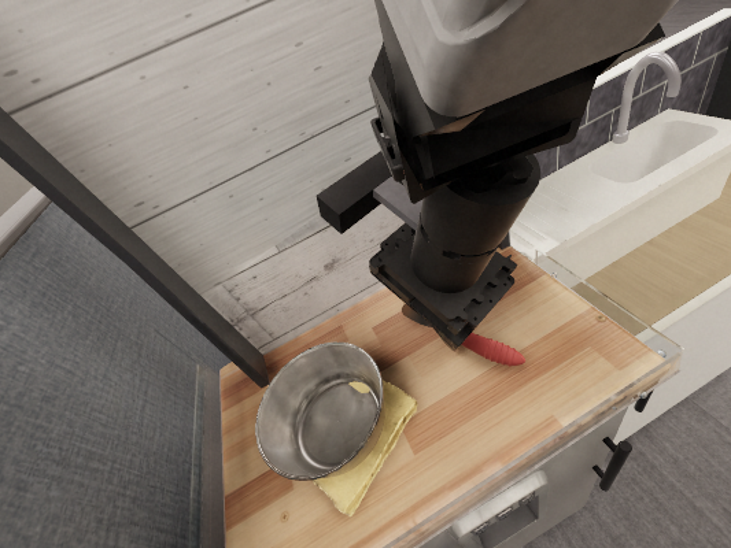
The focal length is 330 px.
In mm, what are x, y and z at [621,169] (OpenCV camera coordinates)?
(405, -164, 490)

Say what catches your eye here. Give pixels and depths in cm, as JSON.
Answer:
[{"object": "silver metal bowl", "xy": [307, 441], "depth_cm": 32.0}, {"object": "spoon", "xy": [504, 352], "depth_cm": 29.6}]

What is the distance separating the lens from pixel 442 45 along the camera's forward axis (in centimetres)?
7.0

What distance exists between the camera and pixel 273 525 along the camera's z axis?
0.951 feet

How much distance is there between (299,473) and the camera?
27.8 centimetres

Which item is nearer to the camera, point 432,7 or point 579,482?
point 432,7

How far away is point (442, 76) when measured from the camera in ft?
0.248

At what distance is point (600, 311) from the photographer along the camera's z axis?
12.12 inches

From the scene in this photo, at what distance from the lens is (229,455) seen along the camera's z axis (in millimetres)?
352

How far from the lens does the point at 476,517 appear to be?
0.328 meters

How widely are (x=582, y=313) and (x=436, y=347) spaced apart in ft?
0.488

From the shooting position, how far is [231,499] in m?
0.320

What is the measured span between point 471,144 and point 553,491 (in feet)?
1.638

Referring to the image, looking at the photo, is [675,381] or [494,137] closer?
[494,137]

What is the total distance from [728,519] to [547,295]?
677mm

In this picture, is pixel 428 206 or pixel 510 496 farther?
pixel 510 496

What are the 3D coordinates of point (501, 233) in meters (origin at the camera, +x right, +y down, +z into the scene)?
(0.078, -0.023, 0.183)

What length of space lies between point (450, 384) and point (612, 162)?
17.06 inches
